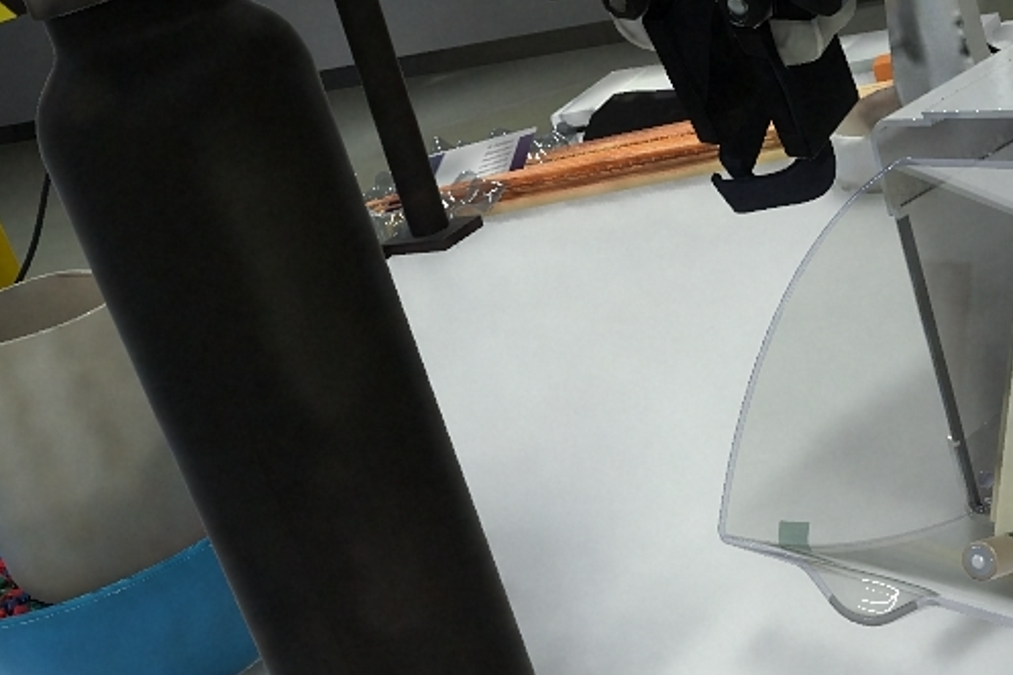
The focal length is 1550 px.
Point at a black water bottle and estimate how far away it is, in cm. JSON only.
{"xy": [265, 209], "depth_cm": 37.4}
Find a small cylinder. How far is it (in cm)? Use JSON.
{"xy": [1005, 549], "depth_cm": 41.5}
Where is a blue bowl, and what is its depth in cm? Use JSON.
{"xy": [135, 673], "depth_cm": 52.4}
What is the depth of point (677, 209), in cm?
88.5
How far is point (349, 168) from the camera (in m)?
0.40
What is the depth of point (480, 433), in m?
0.68
